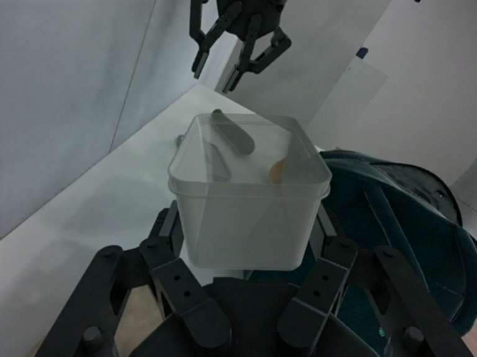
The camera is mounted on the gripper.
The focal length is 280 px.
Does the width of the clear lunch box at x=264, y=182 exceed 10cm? no
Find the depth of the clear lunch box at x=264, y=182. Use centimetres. Roughly 25.4cm.
